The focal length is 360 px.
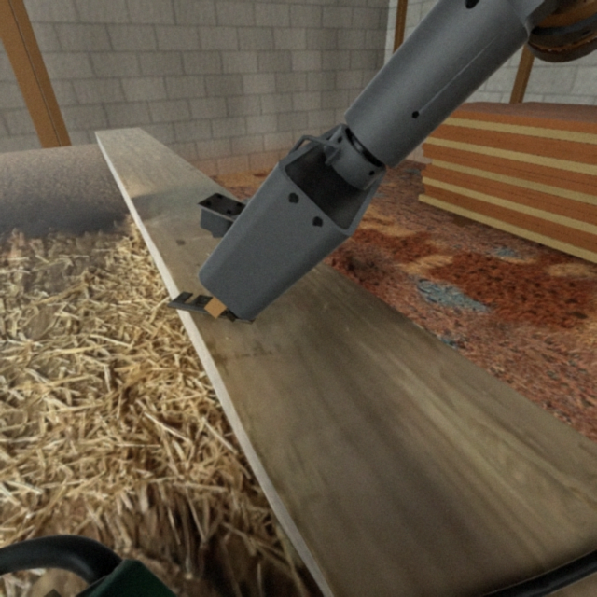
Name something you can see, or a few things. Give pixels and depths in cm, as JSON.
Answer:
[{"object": "grey slotted planer blade", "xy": [176, 304], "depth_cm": 32.1}]

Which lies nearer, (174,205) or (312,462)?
(312,462)

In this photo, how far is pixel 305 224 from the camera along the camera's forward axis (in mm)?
169

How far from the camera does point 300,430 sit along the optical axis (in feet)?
0.744

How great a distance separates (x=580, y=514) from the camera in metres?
0.180

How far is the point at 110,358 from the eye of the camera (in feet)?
1.260

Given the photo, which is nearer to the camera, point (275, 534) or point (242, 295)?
point (242, 295)

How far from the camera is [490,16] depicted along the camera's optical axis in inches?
5.84

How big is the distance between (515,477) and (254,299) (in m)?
0.173

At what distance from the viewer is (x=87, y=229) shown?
70.4 cm

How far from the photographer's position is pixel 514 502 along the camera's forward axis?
0.186 m

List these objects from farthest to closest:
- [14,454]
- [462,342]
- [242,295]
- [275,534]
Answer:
[462,342]
[14,454]
[275,534]
[242,295]

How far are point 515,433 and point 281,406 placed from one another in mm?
146

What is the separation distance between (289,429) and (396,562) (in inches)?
3.51

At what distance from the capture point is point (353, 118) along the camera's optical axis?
0.190 metres

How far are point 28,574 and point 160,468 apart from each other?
91 millimetres

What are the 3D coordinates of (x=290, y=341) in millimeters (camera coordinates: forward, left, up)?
(301, 7, -36)

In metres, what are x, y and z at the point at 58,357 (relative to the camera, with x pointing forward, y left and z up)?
(0.390, 0.259, -0.064)
